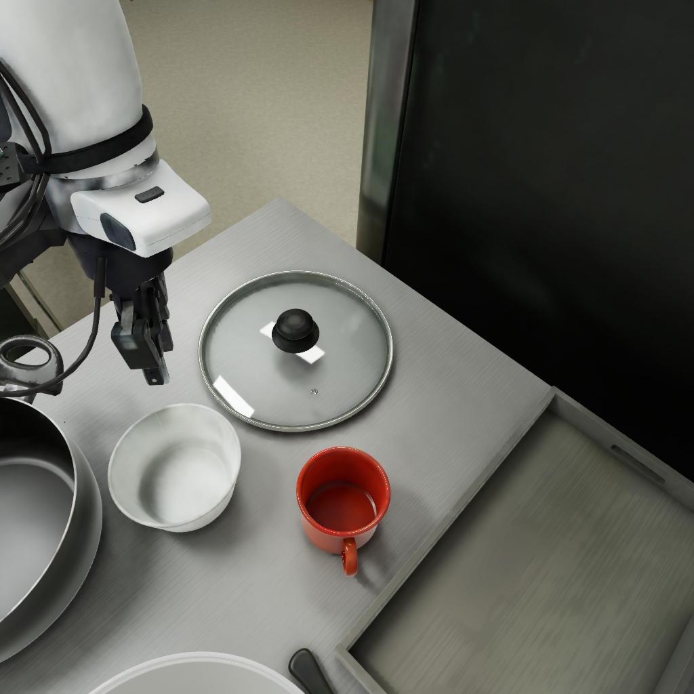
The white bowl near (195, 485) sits 0.596 m from the camera.
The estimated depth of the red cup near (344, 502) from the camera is 0.595 m.
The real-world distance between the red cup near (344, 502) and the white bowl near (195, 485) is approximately 0.163 m.
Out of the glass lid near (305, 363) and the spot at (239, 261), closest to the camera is the glass lid near (305, 363).
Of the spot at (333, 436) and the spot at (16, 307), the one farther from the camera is the spot at (16, 307).
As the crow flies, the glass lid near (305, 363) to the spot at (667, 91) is 0.451 m.
